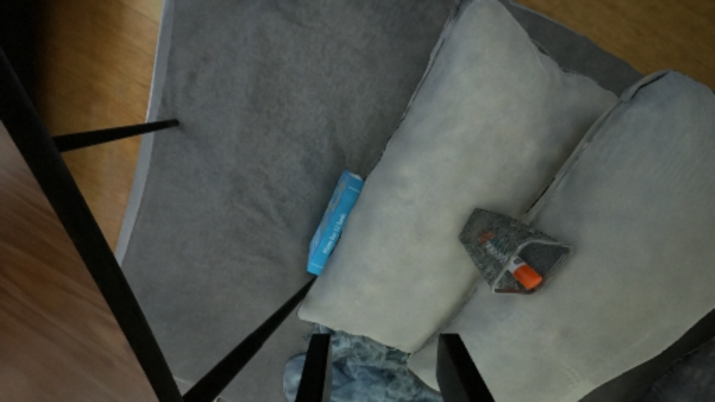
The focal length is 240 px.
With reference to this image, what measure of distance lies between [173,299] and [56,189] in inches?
35.13

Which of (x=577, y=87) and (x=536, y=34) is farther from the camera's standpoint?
(x=536, y=34)

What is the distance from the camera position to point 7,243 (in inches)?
5.93

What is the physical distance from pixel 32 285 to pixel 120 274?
5.5cm

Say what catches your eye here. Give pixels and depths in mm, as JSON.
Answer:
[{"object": "light gray pillow", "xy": [500, 155], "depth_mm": 374}, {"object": "gray pen holder", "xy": [524, 242], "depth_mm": 302}]

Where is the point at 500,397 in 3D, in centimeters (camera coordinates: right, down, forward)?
(28.0, 38.3, 46.4)

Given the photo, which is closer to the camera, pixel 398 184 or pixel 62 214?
pixel 62 214

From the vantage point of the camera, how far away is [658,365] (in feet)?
2.226

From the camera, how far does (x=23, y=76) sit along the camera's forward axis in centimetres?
105.1

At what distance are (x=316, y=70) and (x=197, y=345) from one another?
100.9 cm

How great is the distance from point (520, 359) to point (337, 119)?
1.976ft

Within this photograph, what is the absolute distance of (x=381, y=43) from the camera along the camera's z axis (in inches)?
19.15

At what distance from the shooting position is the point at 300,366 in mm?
797

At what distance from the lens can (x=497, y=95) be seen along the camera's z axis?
34.9cm

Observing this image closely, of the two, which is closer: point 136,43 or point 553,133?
point 553,133

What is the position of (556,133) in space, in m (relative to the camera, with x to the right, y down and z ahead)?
(0.315, -0.107, 0.376)

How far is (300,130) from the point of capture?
0.609 meters

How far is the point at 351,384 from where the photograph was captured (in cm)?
72.1
